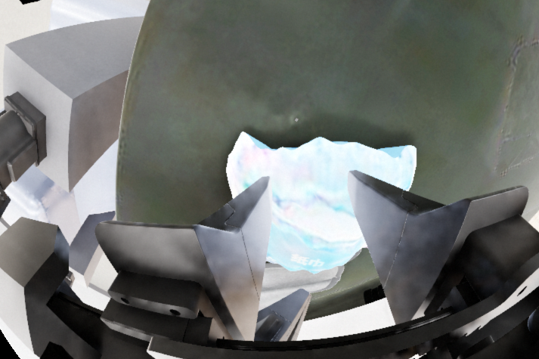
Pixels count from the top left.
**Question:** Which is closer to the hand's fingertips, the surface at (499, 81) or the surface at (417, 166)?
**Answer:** The surface at (417, 166).

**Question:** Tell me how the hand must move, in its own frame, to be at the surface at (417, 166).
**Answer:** 10.5 cm right; 2.0 cm down; 6.2 cm forward.

